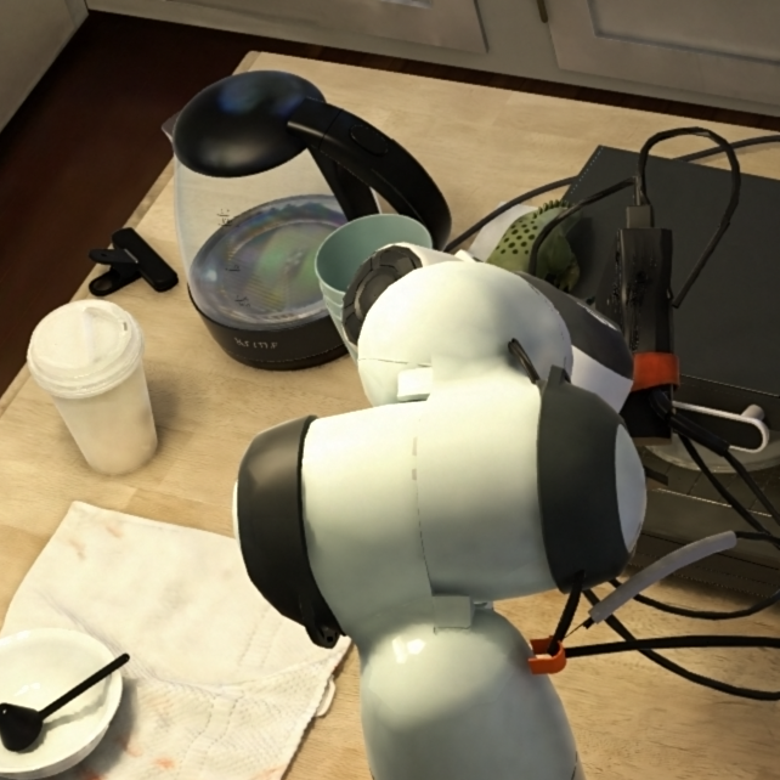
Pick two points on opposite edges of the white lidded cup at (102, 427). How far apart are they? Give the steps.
Real size ≈ 6.4 cm
Endpoints: (74, 438), (151, 409)
Size in the image = √((151 − 74)² + (438 − 409)²) = 82 px
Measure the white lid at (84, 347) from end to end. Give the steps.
Real size ≈ 8.9 cm
Endpoints: (29, 367), (140, 329)
Size in the image = √((140 − 29)² + (367 − 329)²) = 117 px
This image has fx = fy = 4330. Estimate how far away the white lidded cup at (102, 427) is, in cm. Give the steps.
Distance = focal length × real size ÷ size in the image = 4330 × 6.4 ÷ 82 = 338.0 cm
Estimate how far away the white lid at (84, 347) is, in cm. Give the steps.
Distance = focal length × real size ÷ size in the image = 4330 × 8.9 ÷ 117 = 329.4 cm
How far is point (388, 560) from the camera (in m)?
2.254
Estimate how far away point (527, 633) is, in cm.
313.1
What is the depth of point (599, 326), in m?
2.640
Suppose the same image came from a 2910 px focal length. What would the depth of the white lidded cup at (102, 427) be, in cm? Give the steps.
Distance = focal length × real size ÷ size in the image = 2910 × 6.4 ÷ 82 = 227.1 cm
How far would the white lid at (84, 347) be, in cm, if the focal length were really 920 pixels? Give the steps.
Distance = focal length × real size ÷ size in the image = 920 × 8.9 ÷ 117 = 70.0 cm
